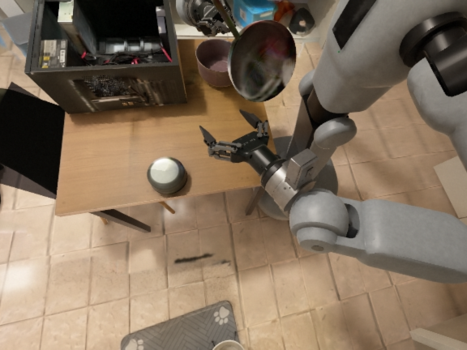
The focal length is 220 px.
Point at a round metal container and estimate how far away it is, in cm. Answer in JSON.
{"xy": [174, 175], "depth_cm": 70.2}
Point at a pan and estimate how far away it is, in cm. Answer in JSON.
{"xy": [254, 69], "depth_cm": 60.6}
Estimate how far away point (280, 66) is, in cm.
63.5
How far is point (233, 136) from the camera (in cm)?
85.8
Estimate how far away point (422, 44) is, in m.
0.400
